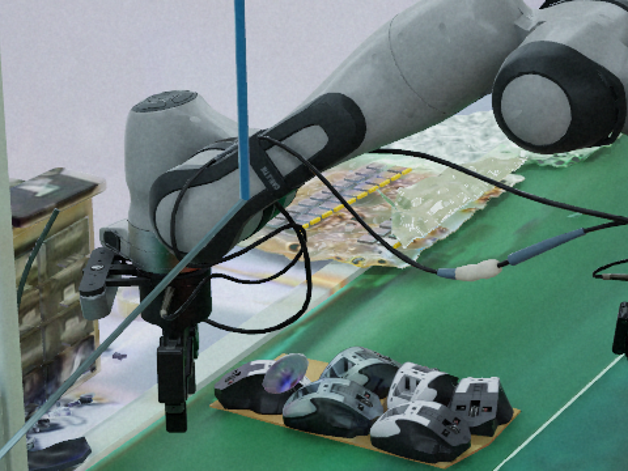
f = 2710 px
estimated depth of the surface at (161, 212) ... 2.6 m
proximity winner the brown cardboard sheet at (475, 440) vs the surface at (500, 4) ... The surface at (500, 4)
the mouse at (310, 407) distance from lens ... 3.1 m
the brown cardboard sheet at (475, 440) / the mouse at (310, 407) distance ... 0.2 m
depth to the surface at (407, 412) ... 3.1 m
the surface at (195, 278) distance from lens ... 2.8 m
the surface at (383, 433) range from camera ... 3.1 m
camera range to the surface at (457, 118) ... 4.1 m
